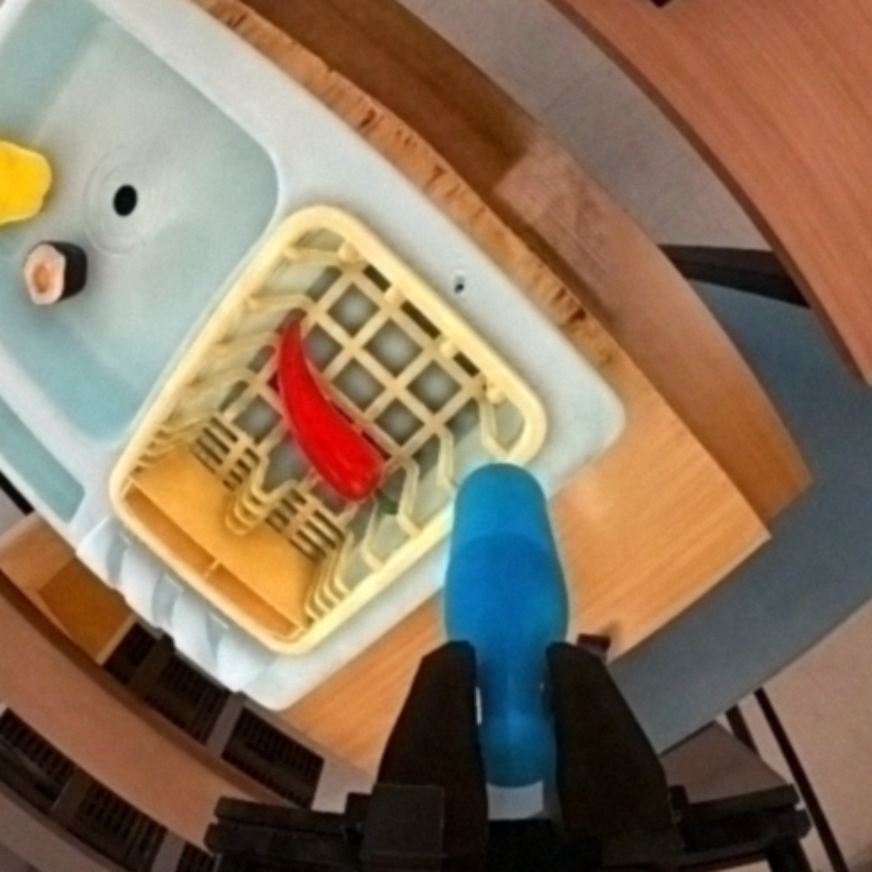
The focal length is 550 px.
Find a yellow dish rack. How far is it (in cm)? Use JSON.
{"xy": [239, 561], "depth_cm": 24.8}
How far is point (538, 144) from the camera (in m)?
0.26
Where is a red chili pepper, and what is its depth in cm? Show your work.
Pixel: (299, 395)
Edge pixels: (298, 445), (343, 417)
Span in the image = sqrt((343 - 298)^2 + (445 - 417)^2) = 53 px
Actual span: about 2.5 cm
Depth = focal length * actual span / span in the image = 550 * 2.5 / 53 = 25.9 cm
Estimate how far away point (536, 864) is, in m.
0.07
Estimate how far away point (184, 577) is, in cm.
24.4
